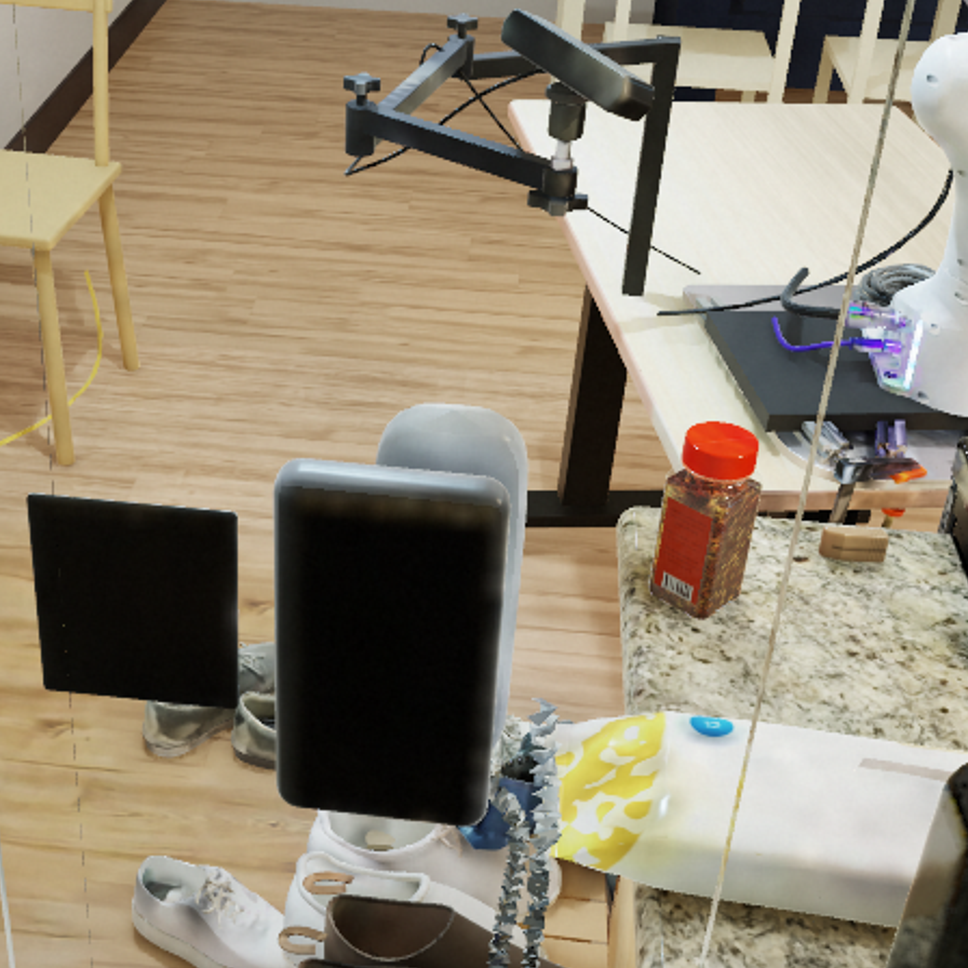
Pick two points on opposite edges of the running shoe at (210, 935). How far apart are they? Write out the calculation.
Physical span ≈ 11.8 cm
Edges: (193, 965), (241, 884)
Span in the image = √((241 − 193)² + (965 − 884)²) = 94 px
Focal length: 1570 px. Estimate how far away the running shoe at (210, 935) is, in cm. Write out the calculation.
Depth = focal length × physical span / span in the image = 1570 × 11.8 / 94 = 197.1 cm
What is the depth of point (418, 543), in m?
0.683
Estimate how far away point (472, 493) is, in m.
0.676
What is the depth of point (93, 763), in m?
2.330
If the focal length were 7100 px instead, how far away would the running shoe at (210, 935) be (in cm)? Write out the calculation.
Depth = focal length × physical span / span in the image = 7100 × 11.8 / 94 = 891.3 cm
